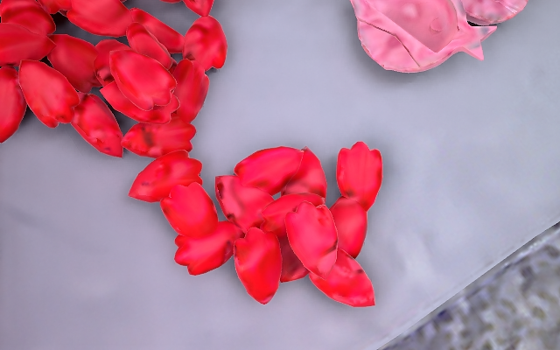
**Question:** How far from the camera would you say pixel (97, 339) is? A rough figure will do.
**Answer:** About 19 cm.

**Question:** For this image, determine the depth of pixel (356, 212). A rough figure will do.
**Answer:** About 20 cm.

**Question:** what is distance of pixel (423, 290) to the camera
A rough figure will do.
**Answer:** About 20 cm.

**Question:** Pixel (264, 84) is how far from the camera? A rough figure will do.
**Answer:** About 22 cm.

**Question:** Is pixel (450, 329) nearer than 50 cm to the camera or not?
**Answer:** Yes.

**Question:** From this vantage point, how far off is pixel (418, 297)? A rough figure will do.
**Answer:** About 20 cm.

